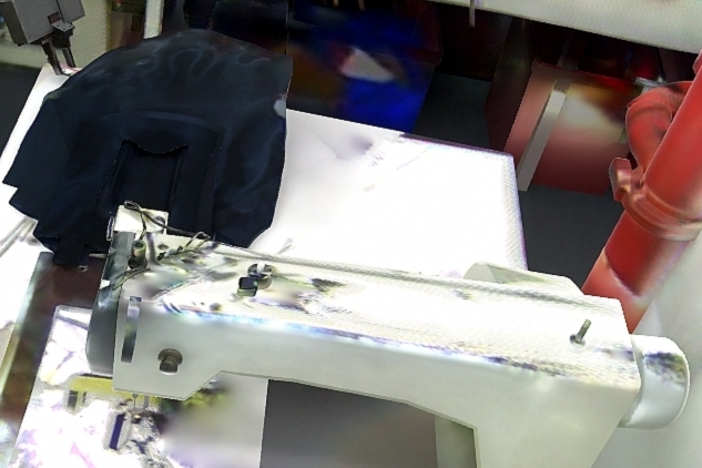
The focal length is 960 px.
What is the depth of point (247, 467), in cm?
133.9
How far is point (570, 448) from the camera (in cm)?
126.2
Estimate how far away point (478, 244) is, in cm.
179.0
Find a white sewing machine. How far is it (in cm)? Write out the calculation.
Pixel: (573, 389)
Endpoints: (100, 287), (664, 428)
Size in the image = √((664 − 100)² + (428 − 287)²) = 581 px
Real size ≈ 72.7 cm
Depth = focal length × real size ÷ size in the image = 960 × 72.7 ÷ 581 = 120.1 cm
